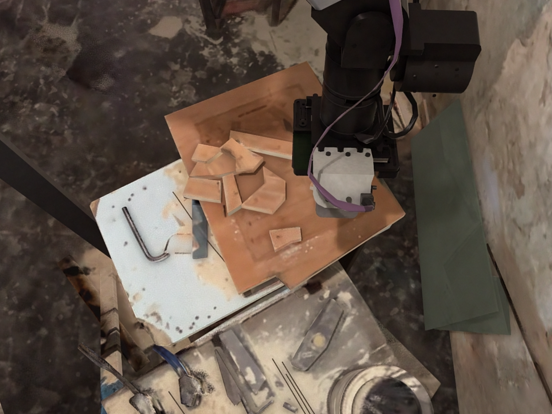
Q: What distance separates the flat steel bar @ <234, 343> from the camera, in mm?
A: Looks like 679 millimeters.
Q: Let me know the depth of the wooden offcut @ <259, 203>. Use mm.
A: About 649 millimeters from the camera.
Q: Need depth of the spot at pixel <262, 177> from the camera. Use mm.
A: Around 678 millimeters.
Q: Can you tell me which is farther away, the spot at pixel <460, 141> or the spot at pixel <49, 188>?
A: My answer is the spot at pixel <460, 141>.
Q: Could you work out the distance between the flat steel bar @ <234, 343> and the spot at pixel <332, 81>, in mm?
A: My estimate is 432 millimeters.
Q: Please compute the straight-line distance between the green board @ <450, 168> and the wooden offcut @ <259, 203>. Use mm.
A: Approximately 675 millimeters.
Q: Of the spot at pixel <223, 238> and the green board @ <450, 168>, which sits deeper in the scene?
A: the green board @ <450, 168>
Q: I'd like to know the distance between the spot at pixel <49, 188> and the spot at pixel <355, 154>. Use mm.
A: It comes to 540 millimeters.
